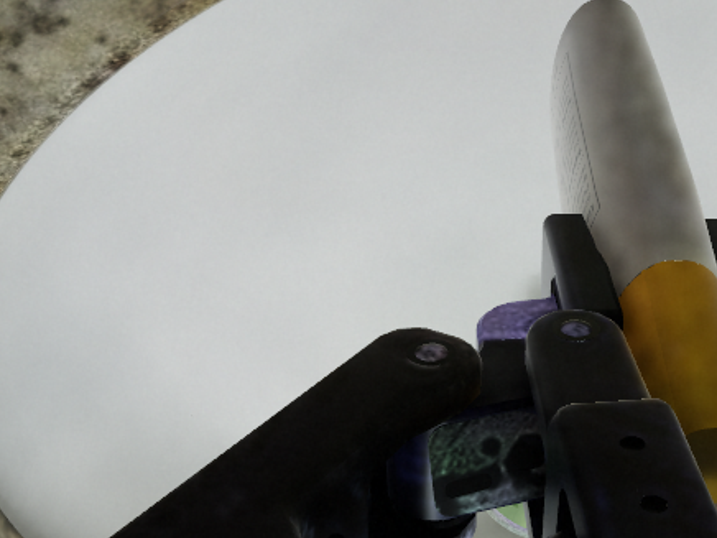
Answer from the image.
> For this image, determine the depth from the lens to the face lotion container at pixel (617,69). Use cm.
Looking through the camera, the face lotion container at pixel (617,69) is about 17.5 centimeters away.
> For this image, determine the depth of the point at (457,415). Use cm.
Looking through the camera, the point at (457,415) is about 11.8 centimeters away.
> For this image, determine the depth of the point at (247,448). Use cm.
Looking through the camera, the point at (247,448) is about 10.3 centimeters away.
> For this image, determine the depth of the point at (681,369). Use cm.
Looking through the camera, the point at (681,369) is about 11.9 centimeters away.
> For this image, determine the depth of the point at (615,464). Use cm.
Looking through the camera, the point at (615,464) is about 9.2 centimeters away.
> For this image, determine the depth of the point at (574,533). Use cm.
Looking through the camera, the point at (574,533) is about 9.4 centimeters away.
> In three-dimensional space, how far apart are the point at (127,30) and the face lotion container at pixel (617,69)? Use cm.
The direct distance between the point at (127,30) and the face lotion container at pixel (617,69) works out to 13.6 centimeters.
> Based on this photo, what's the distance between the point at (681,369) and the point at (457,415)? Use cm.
The distance of the point at (681,369) from the point at (457,415) is about 2.7 centimeters.
